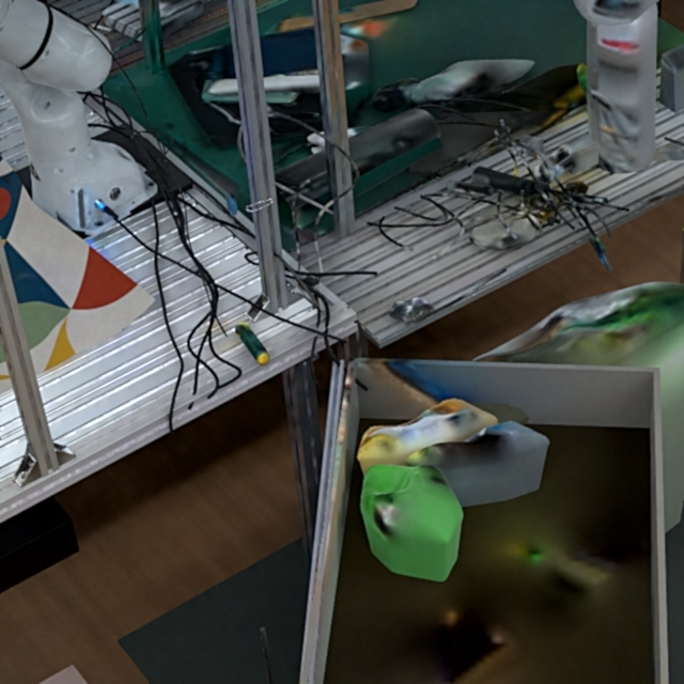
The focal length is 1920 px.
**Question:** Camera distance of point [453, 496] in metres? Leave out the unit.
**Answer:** 2.88

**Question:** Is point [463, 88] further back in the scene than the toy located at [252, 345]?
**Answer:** yes

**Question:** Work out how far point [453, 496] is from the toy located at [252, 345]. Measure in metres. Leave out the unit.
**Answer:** 0.41

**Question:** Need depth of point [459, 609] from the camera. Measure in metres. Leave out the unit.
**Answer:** 2.88

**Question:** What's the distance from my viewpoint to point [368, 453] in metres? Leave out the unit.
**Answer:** 2.98

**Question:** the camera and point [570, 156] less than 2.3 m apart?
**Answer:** no

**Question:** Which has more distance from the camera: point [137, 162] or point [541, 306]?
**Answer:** point [541, 306]

